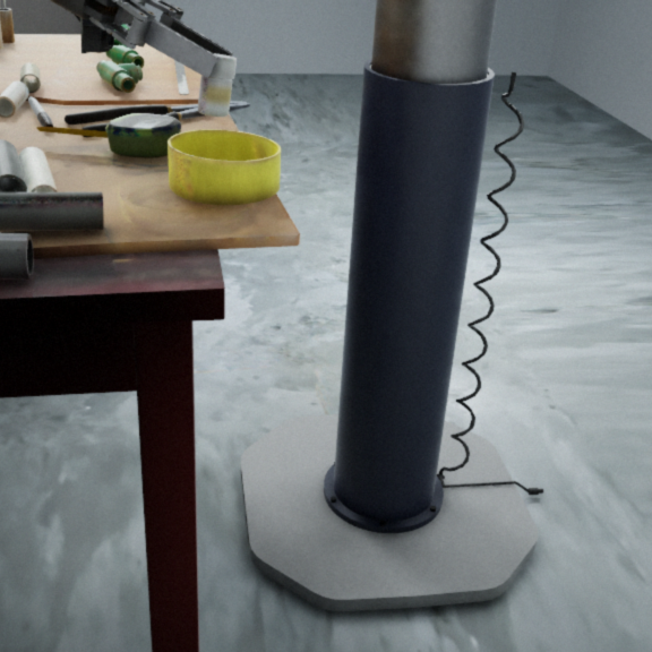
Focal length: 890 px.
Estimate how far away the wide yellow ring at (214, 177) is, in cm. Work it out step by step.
Actual size: about 10.8 cm
Opposite edges: (168, 166), (280, 166)
Size in pixels = 280 - 168 = 112 px
Distance from the camera = focal length * actual size / size in pixels = 890 * 10.8 / 112 = 85.8 cm
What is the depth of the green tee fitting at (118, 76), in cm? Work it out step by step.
Actual size: about 5.4 cm
Opposite edges: (99, 74), (141, 79)
Size in pixels = sqrt((141 - 99)^2 + (79 - 74)^2) = 42 px
Distance from the camera = focal length * actual size / size in pixels = 890 * 5.4 / 42 = 114.4 cm
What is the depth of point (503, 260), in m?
2.56
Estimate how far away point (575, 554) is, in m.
1.51
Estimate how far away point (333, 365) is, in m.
2.01
